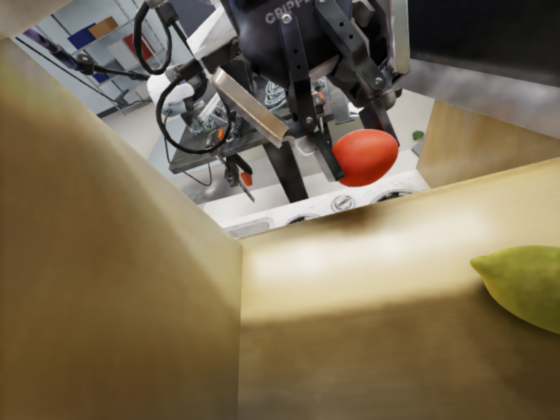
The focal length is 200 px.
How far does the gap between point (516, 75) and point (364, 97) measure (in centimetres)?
14.2

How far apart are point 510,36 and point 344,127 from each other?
1.447m

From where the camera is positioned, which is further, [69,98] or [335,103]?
[335,103]

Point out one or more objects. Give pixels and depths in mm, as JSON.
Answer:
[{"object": "red fruit", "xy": [362, 162], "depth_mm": 129}]

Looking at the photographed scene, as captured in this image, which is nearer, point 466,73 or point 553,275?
point 553,275

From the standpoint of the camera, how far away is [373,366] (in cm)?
11.7

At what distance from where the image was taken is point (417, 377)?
109 mm

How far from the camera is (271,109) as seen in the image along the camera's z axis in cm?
50.6

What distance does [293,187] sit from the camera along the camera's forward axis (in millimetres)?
730

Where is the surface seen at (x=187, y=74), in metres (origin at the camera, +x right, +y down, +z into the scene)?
(-0.098, -0.142, 0.212)

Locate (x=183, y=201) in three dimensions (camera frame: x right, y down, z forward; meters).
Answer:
(-0.062, -0.005, 0.128)

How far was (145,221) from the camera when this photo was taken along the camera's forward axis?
98 mm

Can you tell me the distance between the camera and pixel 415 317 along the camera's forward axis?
12.3 cm

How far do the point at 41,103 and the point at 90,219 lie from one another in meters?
0.043

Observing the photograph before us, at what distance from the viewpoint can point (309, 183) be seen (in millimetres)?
1297

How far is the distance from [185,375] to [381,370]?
4.17 inches

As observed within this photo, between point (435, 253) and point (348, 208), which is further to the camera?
point (348, 208)

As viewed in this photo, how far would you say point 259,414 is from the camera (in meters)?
0.121
